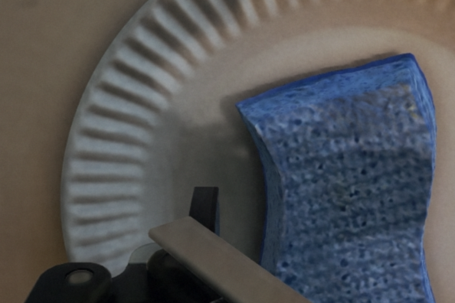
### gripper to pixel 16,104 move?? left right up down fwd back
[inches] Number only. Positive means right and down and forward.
[-5, -1, +2]

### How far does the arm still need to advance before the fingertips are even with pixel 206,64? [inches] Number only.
2

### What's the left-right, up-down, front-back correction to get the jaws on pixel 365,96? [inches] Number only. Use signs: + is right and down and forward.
[+0, -1, +1]

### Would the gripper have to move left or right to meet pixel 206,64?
left

